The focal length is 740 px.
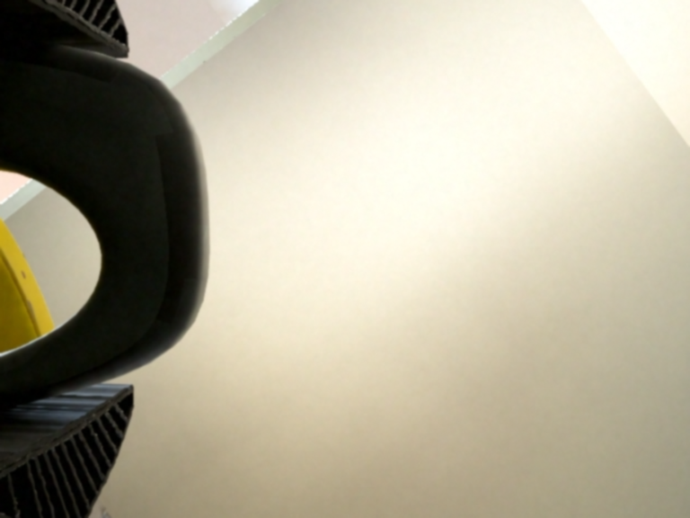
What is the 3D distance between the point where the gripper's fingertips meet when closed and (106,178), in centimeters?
5.3

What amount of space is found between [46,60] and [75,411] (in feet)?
0.245

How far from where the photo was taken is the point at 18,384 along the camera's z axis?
0.145 metres

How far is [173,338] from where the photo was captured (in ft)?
0.501

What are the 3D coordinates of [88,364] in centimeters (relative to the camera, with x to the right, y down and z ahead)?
(-5.1, 2.1, 14.6)

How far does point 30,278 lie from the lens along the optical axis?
0.849 feet

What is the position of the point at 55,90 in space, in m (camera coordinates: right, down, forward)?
(-0.056, -0.033, 0.144)

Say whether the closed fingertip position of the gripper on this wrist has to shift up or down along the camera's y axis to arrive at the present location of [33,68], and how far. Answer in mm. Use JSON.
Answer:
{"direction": "up", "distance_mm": 28}

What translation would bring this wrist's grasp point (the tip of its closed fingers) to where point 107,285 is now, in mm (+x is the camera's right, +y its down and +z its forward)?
(17, 15, -48)

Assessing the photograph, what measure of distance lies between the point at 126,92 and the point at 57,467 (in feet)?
0.250

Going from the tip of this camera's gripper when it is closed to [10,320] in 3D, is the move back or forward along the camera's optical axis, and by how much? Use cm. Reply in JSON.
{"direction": "forward", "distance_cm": 5.1}

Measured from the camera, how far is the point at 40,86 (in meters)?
0.144

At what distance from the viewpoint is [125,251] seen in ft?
0.477

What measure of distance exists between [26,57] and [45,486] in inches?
3.31

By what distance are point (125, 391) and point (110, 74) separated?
7.7cm

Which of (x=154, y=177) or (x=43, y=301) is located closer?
(x=154, y=177)

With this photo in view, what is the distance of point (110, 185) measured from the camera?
0.145 meters

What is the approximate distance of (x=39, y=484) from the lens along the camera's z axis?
0.469 feet

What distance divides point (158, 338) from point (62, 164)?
0.039m

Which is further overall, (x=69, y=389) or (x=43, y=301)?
(x=43, y=301)

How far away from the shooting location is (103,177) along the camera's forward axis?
14.5 centimetres

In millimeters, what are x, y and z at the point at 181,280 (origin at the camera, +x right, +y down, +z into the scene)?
(-33, 4, 149)

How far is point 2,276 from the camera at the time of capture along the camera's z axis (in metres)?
0.245

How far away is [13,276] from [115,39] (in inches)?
4.11
